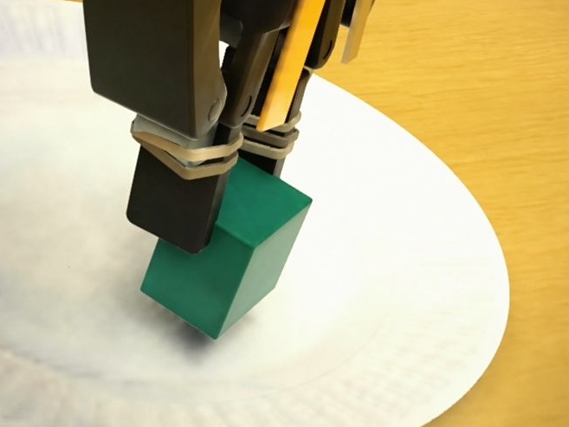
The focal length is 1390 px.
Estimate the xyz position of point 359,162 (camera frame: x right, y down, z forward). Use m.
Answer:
(0.025, -0.017, 0.456)

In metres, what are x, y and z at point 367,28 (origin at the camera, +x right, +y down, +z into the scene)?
(0.035, -0.077, 0.580)

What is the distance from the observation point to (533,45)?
607mm

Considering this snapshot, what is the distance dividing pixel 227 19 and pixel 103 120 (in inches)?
6.15

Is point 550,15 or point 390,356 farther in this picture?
point 550,15

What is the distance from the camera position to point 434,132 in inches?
20.16

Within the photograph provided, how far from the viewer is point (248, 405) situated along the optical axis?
0.345 m

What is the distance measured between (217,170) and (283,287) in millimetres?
84

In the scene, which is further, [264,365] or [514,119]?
[514,119]

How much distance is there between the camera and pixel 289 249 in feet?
1.219

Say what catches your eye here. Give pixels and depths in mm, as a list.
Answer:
- green block (232, 283): 346 mm

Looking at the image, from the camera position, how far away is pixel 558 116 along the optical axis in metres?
0.551

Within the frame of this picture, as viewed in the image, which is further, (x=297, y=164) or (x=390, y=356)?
(x=297, y=164)

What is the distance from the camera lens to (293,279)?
1.333 ft

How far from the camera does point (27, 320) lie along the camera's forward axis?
1.183ft

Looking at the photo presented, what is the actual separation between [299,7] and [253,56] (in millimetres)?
15

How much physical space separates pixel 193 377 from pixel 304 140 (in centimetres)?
12.8

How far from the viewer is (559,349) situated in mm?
412
